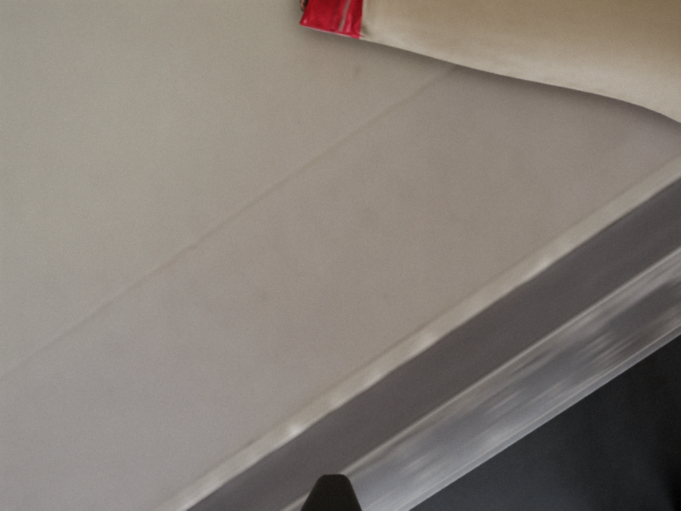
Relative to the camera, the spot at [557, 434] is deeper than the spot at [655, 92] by 54.8 centimetres.
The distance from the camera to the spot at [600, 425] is 67.0 centimetres.
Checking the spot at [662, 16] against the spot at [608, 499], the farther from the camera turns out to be the spot at [608, 499].
